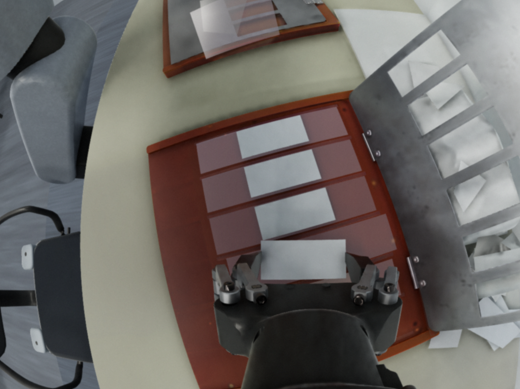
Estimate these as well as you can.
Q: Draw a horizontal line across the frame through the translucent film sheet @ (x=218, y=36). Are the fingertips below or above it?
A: In the frame, the fingertips are below the translucent film sheet @ (x=218, y=36).
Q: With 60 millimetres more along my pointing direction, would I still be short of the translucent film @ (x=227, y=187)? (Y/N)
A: N.
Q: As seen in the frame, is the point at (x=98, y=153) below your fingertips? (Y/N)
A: N.
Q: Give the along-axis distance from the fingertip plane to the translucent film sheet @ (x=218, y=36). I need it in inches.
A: The translucent film sheet @ (x=218, y=36): 4.7 inches.
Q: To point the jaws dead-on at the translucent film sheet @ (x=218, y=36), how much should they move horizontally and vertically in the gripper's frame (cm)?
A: Move the gripper 12.2 centimetres left and 28.2 centimetres up.
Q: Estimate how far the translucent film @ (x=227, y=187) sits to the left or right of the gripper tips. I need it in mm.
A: 80 millimetres left, roughly.
